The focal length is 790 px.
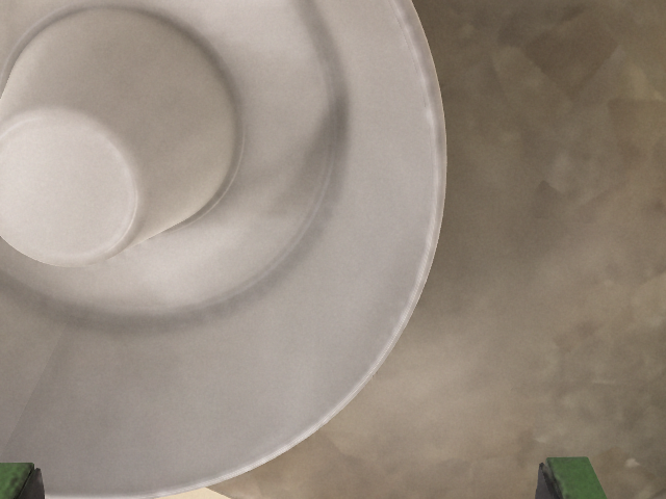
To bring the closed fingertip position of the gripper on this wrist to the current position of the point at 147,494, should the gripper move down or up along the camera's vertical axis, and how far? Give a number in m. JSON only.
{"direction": "down", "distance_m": 0.028}

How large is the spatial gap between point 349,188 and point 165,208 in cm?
6.5

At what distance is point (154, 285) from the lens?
0.903 feet

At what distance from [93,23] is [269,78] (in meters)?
0.055

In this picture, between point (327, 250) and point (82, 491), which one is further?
point (327, 250)

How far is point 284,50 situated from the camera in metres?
0.245

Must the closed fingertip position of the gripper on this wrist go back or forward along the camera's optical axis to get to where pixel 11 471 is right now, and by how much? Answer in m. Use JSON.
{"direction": "back", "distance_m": 0.021}

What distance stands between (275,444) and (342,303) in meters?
0.045

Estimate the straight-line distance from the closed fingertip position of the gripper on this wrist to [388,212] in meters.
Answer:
0.087

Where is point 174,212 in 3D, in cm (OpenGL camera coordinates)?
(-4.5, 1.0, -22.1)

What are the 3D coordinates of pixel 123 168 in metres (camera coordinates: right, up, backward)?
(-0.050, 0.019, -0.189)

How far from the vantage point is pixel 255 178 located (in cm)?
26.1

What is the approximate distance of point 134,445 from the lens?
0.237m

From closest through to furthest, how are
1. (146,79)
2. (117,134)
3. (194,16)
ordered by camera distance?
(117,134), (146,79), (194,16)

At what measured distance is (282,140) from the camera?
25.6cm

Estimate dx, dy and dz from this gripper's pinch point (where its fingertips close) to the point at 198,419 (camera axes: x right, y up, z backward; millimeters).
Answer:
(-34, -11, -87)

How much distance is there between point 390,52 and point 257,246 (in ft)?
0.328

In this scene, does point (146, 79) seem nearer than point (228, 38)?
Yes

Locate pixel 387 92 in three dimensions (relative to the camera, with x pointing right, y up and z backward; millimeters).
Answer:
(14, 42, -207)

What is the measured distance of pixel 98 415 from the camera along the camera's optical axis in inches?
9.71

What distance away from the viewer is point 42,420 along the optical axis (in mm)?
241

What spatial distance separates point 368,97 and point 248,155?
0.052m

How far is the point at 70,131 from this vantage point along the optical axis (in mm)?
185

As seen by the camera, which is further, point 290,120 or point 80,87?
point 290,120

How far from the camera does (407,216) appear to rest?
207 mm

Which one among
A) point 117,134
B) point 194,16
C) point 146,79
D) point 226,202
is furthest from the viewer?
point 226,202
